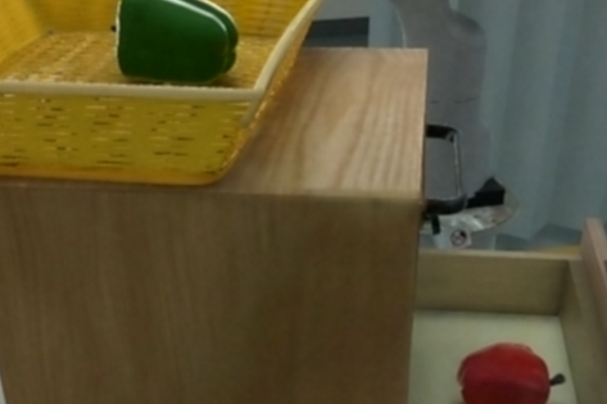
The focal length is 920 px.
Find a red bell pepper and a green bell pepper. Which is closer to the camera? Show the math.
Red bell pepper: at (493, 385), depth ≈ 78.2 cm
Green bell pepper: at (148, 17), depth ≈ 70.8 cm
Compare the depths: 70.8 < 78.2
Answer: green bell pepper
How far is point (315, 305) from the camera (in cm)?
63.7
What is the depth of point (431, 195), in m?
1.309
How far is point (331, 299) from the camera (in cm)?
63.3
